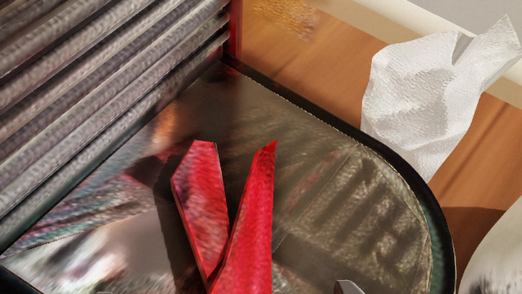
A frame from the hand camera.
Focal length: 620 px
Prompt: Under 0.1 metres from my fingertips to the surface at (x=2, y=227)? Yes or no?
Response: Yes.

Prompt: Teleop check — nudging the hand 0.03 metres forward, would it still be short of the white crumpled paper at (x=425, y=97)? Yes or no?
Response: Yes.

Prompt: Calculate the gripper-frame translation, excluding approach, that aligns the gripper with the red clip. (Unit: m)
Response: 0.004 left and 0.002 up

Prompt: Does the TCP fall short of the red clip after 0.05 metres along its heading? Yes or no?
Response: No.

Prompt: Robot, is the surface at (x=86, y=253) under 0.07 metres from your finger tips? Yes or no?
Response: Yes.

